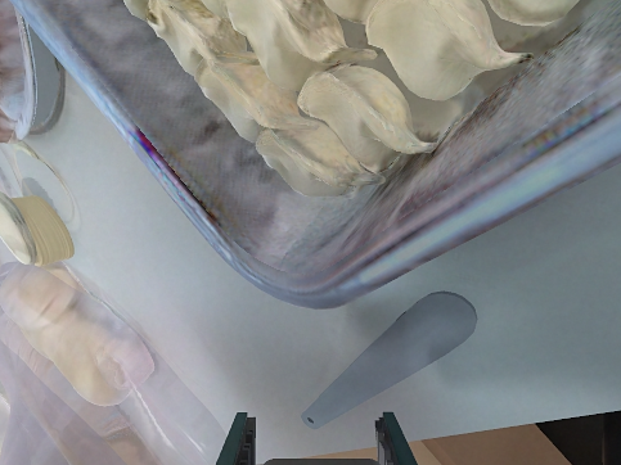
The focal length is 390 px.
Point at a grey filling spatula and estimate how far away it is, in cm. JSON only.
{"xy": [415, 338], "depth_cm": 17.2}
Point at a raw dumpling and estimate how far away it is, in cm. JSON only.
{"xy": [306, 44], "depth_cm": 10.8}
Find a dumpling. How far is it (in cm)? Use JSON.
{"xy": [441, 45], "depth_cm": 9.0}
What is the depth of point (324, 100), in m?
0.119
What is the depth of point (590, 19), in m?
0.089
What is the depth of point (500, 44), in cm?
11.0
